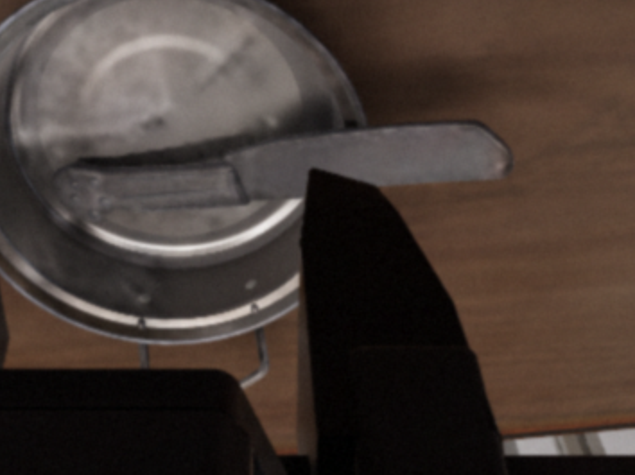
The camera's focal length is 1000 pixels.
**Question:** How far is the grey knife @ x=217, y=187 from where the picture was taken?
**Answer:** 24.4 centimetres

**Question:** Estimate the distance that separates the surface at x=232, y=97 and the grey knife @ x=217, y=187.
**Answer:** 2.5 centimetres

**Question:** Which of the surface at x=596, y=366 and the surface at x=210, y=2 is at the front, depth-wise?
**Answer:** the surface at x=210, y=2

